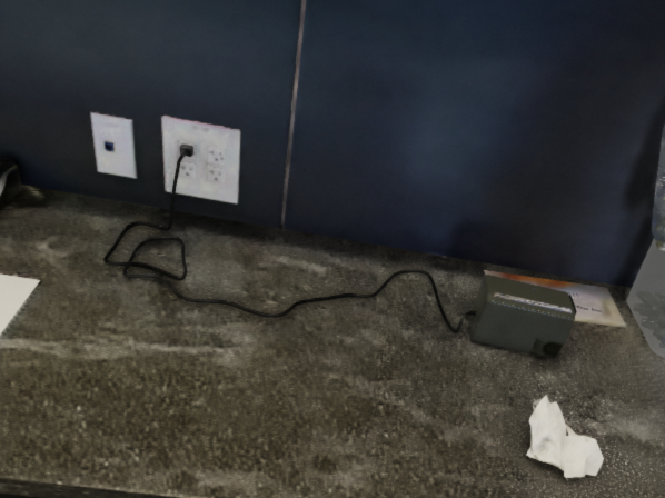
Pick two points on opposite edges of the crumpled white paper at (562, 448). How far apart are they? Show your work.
Actual size ≈ 12.5 cm
Edges: (530, 417), (590, 475)
Size in pixels = sqrt((590 - 530)^2 + (475 - 417)^2) = 83 px
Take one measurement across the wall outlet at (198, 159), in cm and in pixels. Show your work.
Actual size ≈ 14.0 cm
Edges: (162, 153), (240, 166)
Size in pixels = sqrt((240 - 162)^2 + (166 - 153)^2) = 79 px
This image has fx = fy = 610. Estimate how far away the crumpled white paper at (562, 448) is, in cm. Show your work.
Depth = focal length * actual size / size in pixels = 610 * 12.5 / 83 = 91.9 cm
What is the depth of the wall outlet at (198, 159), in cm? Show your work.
Depth = focal length * actual size / size in pixels = 610 * 14.0 / 79 = 108.1 cm
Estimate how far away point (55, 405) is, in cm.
80.3
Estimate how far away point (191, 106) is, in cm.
105.6
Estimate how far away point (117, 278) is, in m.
1.011
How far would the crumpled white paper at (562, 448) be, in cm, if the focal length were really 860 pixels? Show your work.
Depth = focal length * actual size / size in pixels = 860 * 12.5 / 83 = 129.5 cm
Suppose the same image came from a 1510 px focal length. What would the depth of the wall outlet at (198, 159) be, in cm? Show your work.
Depth = focal length * actual size / size in pixels = 1510 * 14.0 / 79 = 267.6 cm
